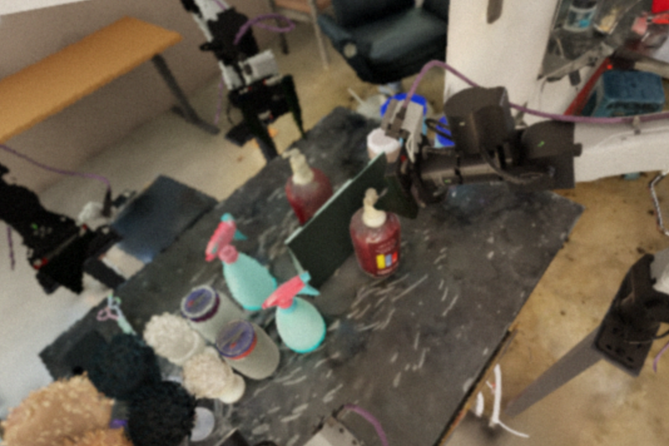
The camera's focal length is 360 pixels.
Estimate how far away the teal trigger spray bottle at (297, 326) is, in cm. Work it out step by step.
Actual span ~ 7.9 cm
Endpoints: (281, 336), (319, 313)
Span in pixels = sqrt((319 - 281)**2 + (336 - 313)**2) = 44 px
Distance from the camera = focal length * actual span / span in pixels = 360 * 7.9 / 44 = 64.6 cm
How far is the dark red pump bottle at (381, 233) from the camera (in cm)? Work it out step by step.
Actual span ~ 9.7 cm
Endpoints: (349, 233), (400, 233)
Span in pixels = 400 - 349 = 51 px
Distance from the camera = focal length * actual span / span in pixels = 360 * 9.7 / 51 = 68.5 cm
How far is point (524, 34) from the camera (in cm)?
111.7
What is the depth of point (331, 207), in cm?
72.6
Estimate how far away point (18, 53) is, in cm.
29.0
